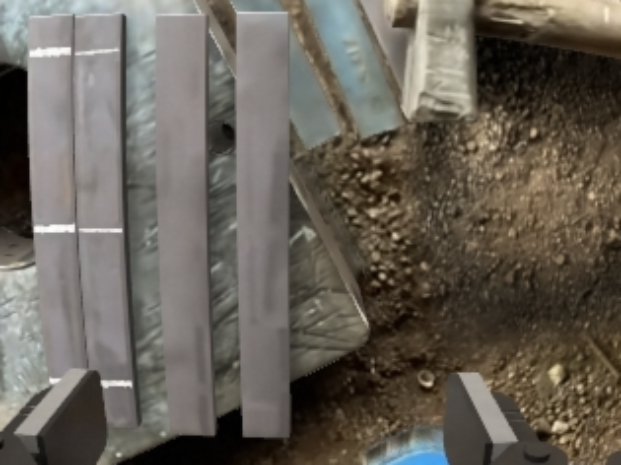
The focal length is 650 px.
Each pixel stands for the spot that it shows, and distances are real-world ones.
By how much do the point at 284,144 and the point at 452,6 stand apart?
11.9 centimetres

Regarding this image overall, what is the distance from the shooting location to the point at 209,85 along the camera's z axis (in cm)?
30.3

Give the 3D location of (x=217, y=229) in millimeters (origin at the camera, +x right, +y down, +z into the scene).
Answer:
(-45, -1, 317)

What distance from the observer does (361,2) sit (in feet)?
1.162

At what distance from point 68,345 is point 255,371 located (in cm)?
9.9

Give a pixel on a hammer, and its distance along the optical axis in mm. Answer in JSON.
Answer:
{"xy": [448, 14], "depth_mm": 325}

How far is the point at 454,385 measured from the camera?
144mm

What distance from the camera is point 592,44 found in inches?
12.94

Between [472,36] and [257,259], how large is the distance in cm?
16.2

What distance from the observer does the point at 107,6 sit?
0.296 meters

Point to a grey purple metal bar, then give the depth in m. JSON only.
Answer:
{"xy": [178, 176], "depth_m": 0.303}

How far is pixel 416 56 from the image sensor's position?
330mm

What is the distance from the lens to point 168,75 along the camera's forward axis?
294 mm

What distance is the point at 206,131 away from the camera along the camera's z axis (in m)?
0.299

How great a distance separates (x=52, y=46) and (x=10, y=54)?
0.029 meters

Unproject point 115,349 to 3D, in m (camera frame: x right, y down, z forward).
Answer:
(-0.100, 0.060, 0.321)
